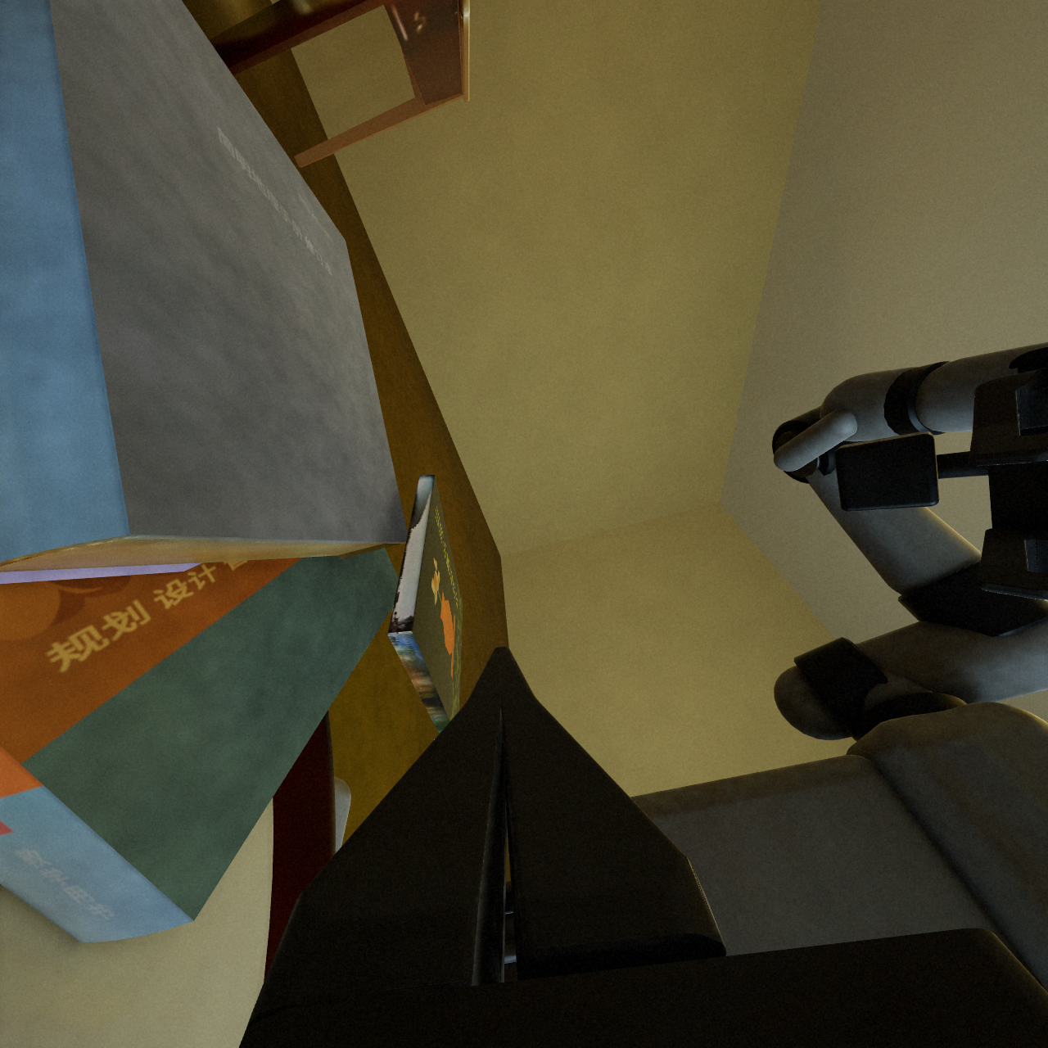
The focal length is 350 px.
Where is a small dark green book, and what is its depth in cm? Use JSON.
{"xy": [427, 621], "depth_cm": 15.3}
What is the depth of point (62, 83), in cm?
7.4
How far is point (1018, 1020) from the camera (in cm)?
2.8
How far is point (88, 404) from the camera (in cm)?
6.7
